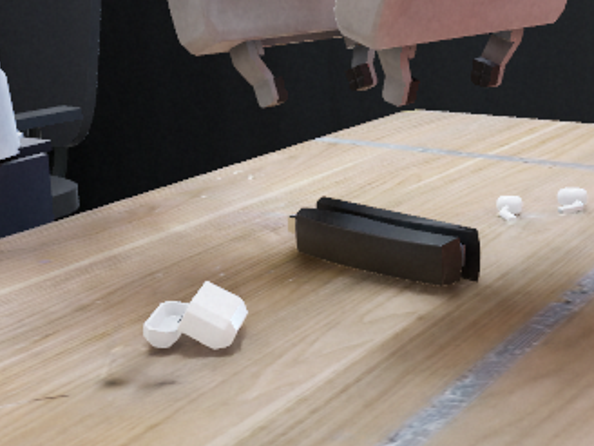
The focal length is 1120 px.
Operator: How much farther from the camera is point (383,164) than the white earbud case @ (221,323)? (Unit: mm) Tell me briefly.
Robot: About 479mm.
Operator: In terms of distance to the camera, which is greater: point (238,42) or point (484,184)? Tell me briefly.
Robot: Point (484,184) sits farther back.
Operator: What's the 3D distance point (383,164) to point (55,334)? (Unit: mm) Tell me briefly.
Robot: My estimate is 513mm.
Operator: From the camera, how far is point (555,298)? (Unit: mm) Tell me briefly.
Robot: Close to 743mm.
